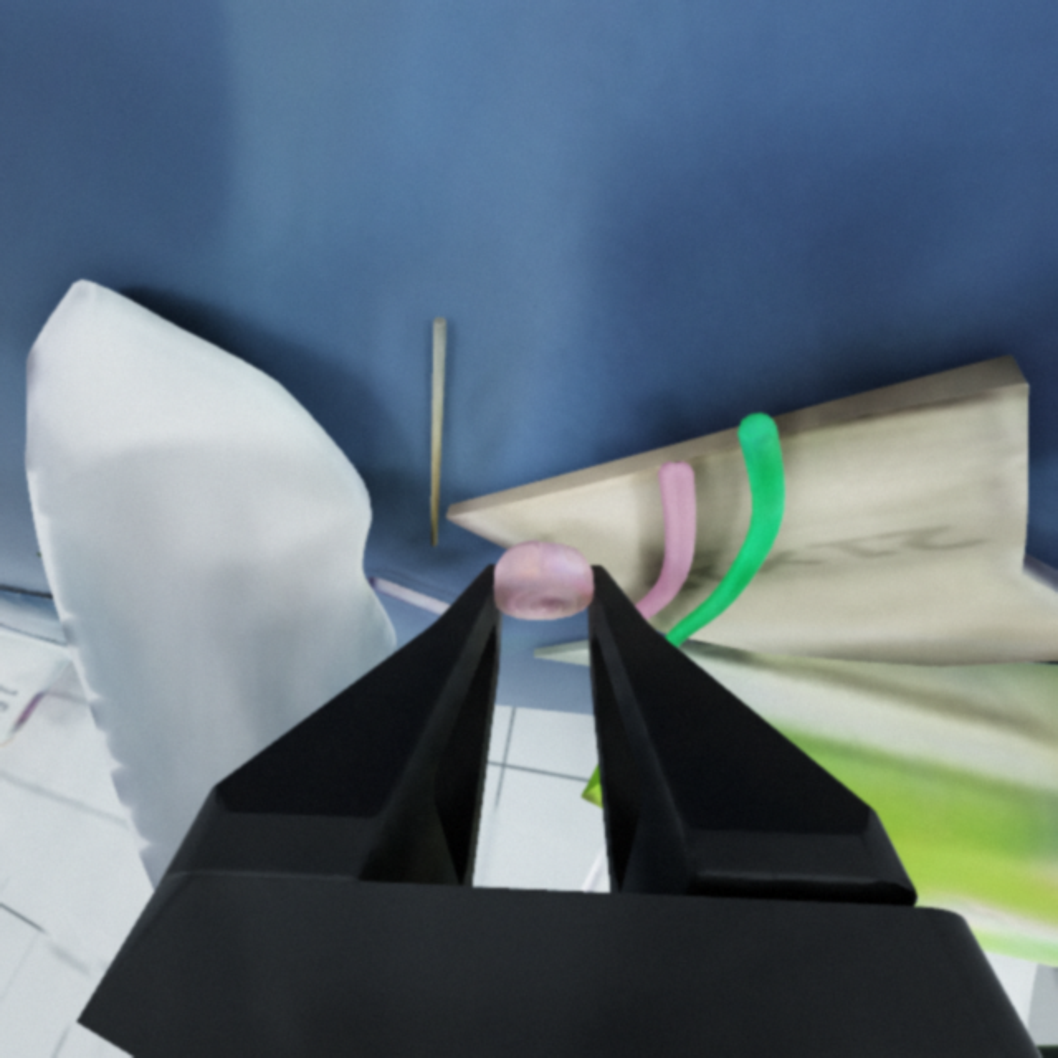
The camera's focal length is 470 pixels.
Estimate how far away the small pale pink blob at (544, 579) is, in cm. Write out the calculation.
Actual size: about 2.1 cm
Edge pixels: (494, 579), (593, 579)
Size in pixels = 593 - 494 = 99 px
Depth = focal length * actual size / size in pixels = 470 * 2.1 / 99 = 10.0 cm
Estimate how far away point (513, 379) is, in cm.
9.2
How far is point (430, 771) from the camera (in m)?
0.060
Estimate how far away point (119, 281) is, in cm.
8.8
